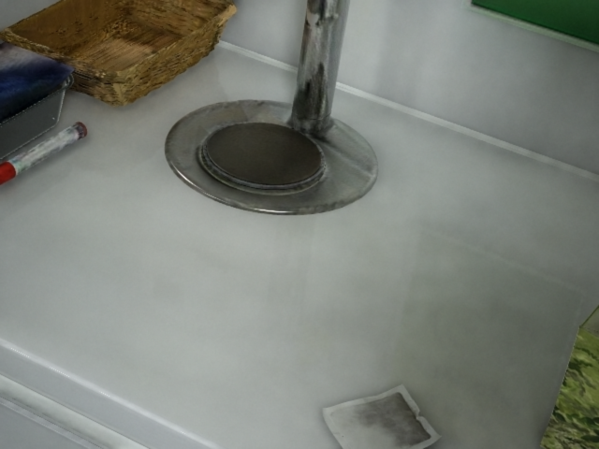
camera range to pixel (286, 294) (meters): 1.060
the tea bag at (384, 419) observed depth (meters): 0.931
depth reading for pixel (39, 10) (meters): 1.320
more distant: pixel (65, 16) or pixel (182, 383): pixel (65, 16)
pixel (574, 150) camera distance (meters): 1.290
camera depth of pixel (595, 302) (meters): 1.106
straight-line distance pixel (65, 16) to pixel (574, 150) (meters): 0.584
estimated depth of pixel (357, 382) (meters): 0.976
